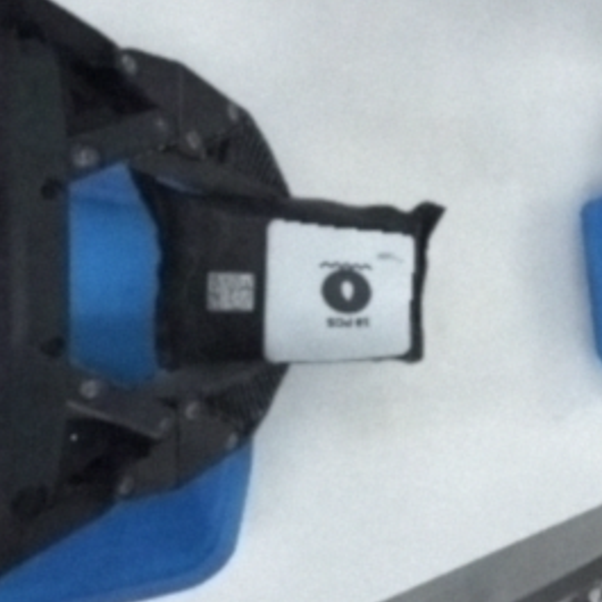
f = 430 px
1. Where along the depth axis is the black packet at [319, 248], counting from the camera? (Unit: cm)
17.9 cm.
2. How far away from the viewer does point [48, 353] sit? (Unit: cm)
8.4 cm.
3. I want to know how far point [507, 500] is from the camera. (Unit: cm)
42.7 cm.
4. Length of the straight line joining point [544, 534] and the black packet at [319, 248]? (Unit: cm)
182.8 cm.
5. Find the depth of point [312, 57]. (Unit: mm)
312 mm.
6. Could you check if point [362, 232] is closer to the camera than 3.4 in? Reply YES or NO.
NO.
